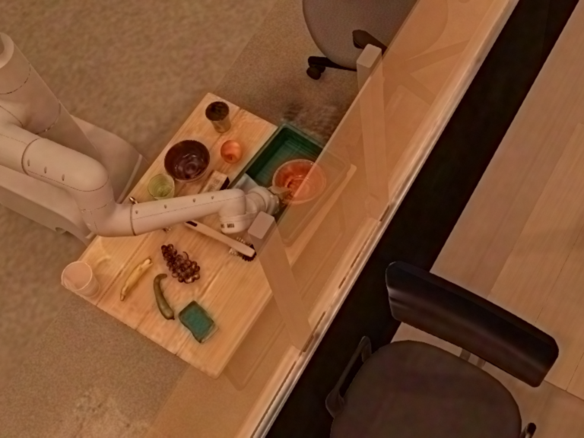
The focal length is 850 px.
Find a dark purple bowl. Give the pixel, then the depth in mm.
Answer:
(193, 162), 2736 mm

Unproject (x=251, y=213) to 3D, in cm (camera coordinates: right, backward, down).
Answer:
(-11.4, -237.7, -1.6)

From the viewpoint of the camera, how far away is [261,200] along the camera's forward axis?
2.428 m

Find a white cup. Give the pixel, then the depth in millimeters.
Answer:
(86,280), 2592 millimeters

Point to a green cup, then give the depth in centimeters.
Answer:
(161,181), 269.2 centimeters

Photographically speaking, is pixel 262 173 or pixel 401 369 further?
pixel 262 173

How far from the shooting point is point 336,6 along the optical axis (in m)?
2.839

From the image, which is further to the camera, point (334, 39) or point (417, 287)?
point (334, 39)

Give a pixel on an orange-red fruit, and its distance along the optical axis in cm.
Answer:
(232, 147), 266.5 cm

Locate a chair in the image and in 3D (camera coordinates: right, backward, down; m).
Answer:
(423, 382), at (0.358, -2.306, 0.444)

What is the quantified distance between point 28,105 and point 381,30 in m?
1.138

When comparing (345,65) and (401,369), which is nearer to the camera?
(401,369)

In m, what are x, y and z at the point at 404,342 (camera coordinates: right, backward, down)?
(0.314, -2.363, 0.343)

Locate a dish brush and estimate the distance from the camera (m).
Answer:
(238, 247), 2.561 m

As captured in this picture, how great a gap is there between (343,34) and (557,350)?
4.497 ft

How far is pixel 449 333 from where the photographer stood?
2194 mm

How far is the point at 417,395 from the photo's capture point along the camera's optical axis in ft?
7.527

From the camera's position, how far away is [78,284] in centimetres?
257.2

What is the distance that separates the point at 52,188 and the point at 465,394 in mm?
1545

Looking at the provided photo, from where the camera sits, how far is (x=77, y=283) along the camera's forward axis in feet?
8.425

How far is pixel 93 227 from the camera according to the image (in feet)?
7.628

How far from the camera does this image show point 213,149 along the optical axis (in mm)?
2756

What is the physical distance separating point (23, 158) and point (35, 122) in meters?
0.245
